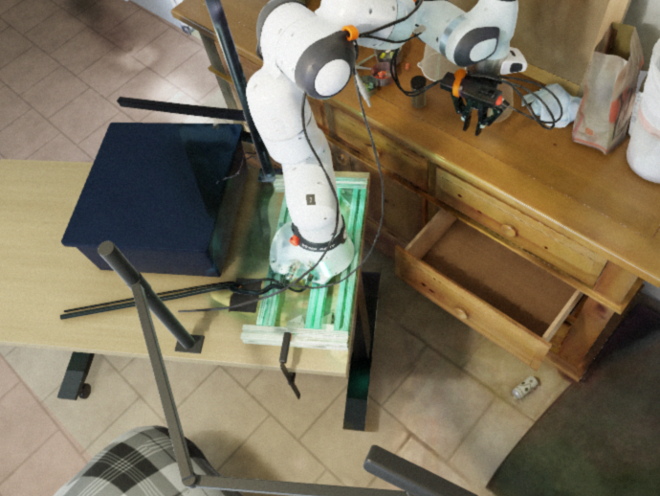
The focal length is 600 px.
ok so pixel (x=624, y=27) and pixel (x=497, y=227), which one is further away from the camera in this shot

pixel (x=497, y=227)

I'm checking: the brown paper bag near (x=591, y=129) further than 7 ft from the camera? Return a boolean.

false

Can you see whether pixel (x=517, y=144) or pixel (x=285, y=51) is farther from the camera?

pixel (x=517, y=144)

